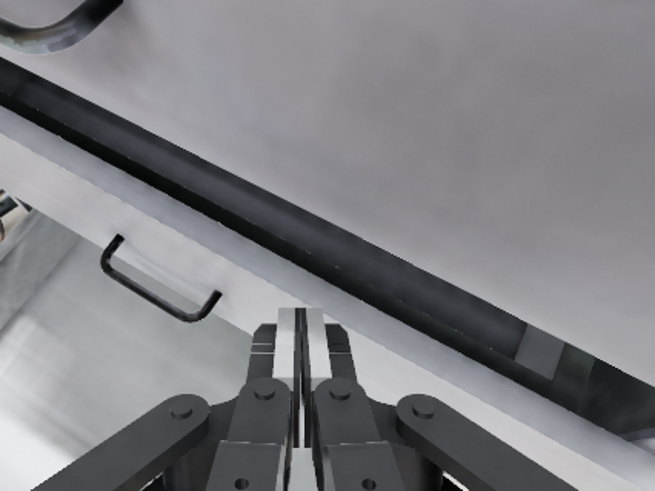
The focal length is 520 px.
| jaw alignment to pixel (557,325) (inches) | 3.3 right / 0.0 up |
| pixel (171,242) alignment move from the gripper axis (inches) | 3.1 left / 1.5 down |
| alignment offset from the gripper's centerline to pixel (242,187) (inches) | 1.8 left / 1.6 down |
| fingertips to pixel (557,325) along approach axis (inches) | 0.4 |
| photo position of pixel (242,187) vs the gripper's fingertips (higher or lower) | higher |
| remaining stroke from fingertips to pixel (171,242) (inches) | 6.7 |
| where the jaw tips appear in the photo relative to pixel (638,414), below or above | above |
